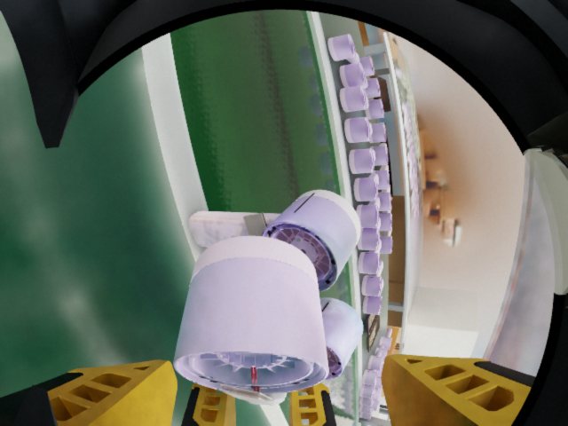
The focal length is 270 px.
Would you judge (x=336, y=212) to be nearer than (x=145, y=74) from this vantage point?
Yes

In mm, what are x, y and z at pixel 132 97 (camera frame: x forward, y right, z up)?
(210, -145, 111)

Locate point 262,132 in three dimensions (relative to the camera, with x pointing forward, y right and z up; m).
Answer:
(0.396, -0.033, 0.123)

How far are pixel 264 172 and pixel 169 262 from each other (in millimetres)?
208

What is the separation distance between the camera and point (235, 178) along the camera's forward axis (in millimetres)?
353

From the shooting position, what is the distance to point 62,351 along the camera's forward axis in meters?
0.151

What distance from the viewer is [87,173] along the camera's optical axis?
0.595ft

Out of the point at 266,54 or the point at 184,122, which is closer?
the point at 184,122

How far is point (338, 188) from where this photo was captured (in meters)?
0.644

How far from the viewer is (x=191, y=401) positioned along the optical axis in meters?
0.135

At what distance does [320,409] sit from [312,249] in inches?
4.40

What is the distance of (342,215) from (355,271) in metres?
0.590

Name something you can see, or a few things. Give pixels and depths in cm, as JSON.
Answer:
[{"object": "fan", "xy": [259, 355], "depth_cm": 11.2}]

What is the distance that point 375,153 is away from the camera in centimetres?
79.5

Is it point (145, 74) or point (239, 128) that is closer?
point (145, 74)

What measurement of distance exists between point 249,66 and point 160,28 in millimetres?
413

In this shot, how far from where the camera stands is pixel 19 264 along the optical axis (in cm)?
13.0

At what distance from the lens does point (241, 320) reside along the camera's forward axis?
8.3 cm
